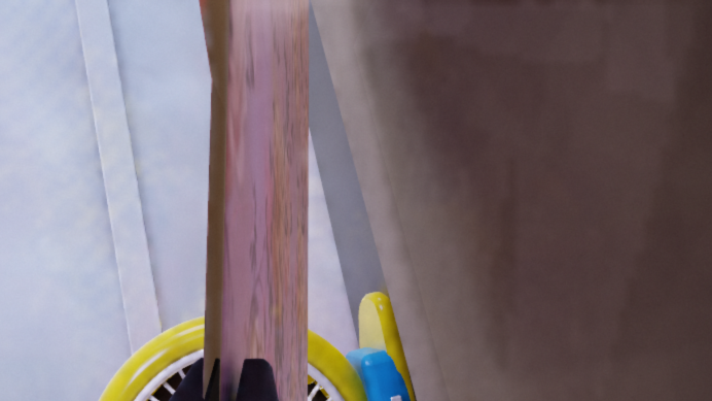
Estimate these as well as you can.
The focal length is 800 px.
For this image, determine the depth of the spot at (657, 379).
10.9 inches
Moving forward 20 inches along where it's aimed, does the hand stay short of the spot at (476, 203)? Yes or no?
no
Give the along-axis distance from the fingertip plane to the spot at (283, 298).
3.5 inches
Does the ray from the fingers go within 1.3 inches of the spot at (283, 298)? Yes or no?
no
